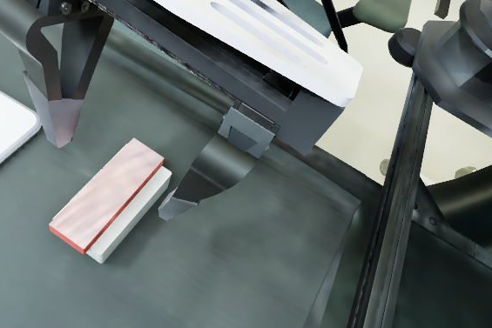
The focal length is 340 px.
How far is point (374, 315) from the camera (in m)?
0.224
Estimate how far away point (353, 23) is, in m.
0.717
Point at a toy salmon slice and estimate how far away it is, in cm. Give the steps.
Position in the image: (76, 219)
Edges: (65, 240), (147, 147)
Apparent size = √((147 - 65)² + (240 - 147)²) = 124 px
Actual size ≈ 7.5 cm
Depth = focal length × actual size / apparent size = 340 × 7.5 / 124 = 20.6 cm
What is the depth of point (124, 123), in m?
0.264
